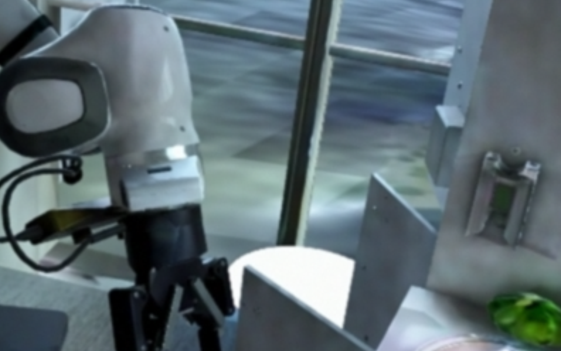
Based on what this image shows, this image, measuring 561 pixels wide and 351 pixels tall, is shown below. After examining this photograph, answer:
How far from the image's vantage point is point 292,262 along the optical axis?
2501 millimetres

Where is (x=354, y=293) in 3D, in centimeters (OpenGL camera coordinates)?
(11.4, -18.2, -135.4)

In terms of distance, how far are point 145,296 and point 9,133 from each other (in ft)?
0.60

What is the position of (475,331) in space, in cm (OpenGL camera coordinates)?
(16.8, -13.6, -76.6)

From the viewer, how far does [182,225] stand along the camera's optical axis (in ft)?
2.55

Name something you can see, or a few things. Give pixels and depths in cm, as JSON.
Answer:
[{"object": "green toy vegetable", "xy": [524, 307], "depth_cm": 75.0}]

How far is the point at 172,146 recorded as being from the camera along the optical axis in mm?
764

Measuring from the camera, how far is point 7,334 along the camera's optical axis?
1333 mm

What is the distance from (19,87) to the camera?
0.75 m

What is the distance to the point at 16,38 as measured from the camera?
868 millimetres

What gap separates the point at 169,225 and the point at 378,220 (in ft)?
1.82

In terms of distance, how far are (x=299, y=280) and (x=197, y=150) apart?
1.66 m

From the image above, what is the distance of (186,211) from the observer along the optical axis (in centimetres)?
77.9

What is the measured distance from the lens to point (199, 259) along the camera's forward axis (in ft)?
2.72
